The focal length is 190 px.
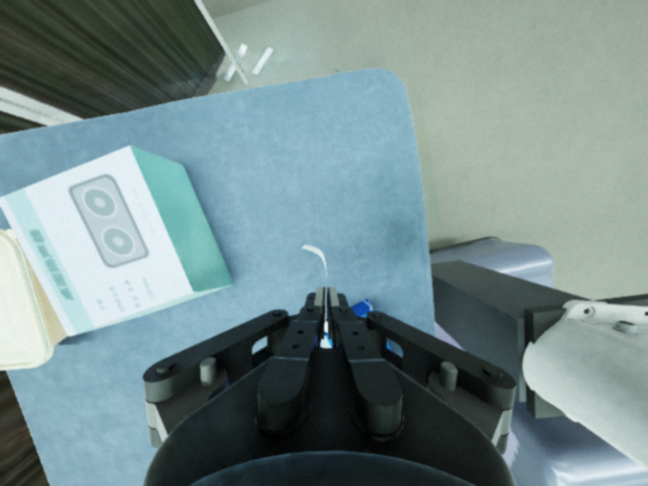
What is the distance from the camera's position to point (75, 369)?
0.306m

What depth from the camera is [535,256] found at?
60.9 centimetres

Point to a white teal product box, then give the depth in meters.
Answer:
(132,239), 0.205 meters

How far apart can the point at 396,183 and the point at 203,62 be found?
3.078 ft

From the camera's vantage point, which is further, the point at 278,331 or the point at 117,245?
the point at 117,245

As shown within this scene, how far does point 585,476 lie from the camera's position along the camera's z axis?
277mm

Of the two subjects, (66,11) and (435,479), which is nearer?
(435,479)

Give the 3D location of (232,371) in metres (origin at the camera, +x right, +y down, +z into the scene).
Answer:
(-0.038, 0.053, 0.078)

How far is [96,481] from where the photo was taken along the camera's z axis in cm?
33.2

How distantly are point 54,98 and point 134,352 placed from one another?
719mm

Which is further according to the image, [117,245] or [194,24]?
[194,24]

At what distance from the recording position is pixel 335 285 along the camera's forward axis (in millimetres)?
279

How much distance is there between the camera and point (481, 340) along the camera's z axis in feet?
1.182

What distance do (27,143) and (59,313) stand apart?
0.254m

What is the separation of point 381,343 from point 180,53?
1.025 m

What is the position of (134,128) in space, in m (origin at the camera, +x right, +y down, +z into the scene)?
(-0.263, -0.159, 0.259)

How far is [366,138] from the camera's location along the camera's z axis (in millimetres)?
253

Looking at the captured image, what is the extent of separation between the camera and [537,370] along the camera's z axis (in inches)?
10.37
